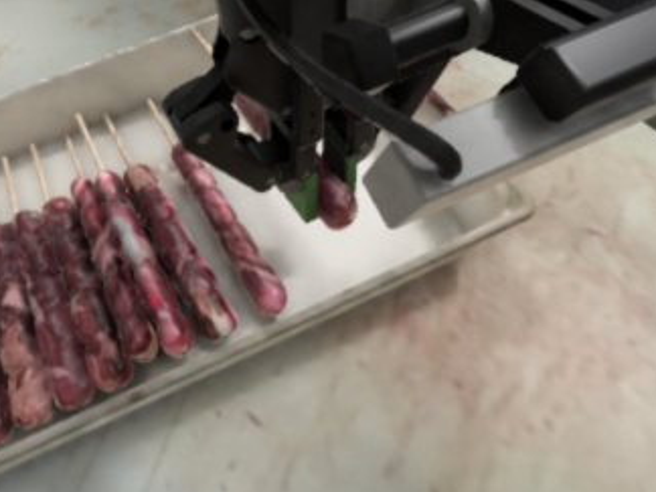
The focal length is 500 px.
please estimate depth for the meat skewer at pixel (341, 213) Roughly 0.252 meters
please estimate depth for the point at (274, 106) Roughly 0.192 meters
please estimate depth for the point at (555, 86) Roughly 0.094 meters
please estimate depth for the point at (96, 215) Roughly 0.302 meters
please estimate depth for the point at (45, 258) Roughly 0.289 meters
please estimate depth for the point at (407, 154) Roughly 0.093 meters
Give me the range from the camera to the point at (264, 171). Roughly 0.212 meters
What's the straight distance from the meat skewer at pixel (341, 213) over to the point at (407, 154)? Roughly 0.159 meters
